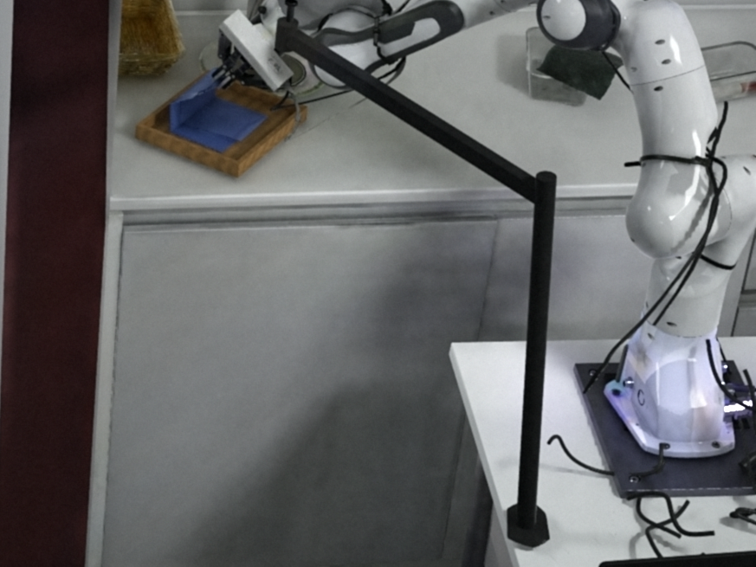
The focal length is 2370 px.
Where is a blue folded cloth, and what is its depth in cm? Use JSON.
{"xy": [198, 107], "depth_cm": 382.6}
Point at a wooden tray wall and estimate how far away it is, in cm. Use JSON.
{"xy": [216, 157], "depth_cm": 369.4}
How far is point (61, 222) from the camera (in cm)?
361.0
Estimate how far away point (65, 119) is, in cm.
351.5
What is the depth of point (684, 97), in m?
3.307
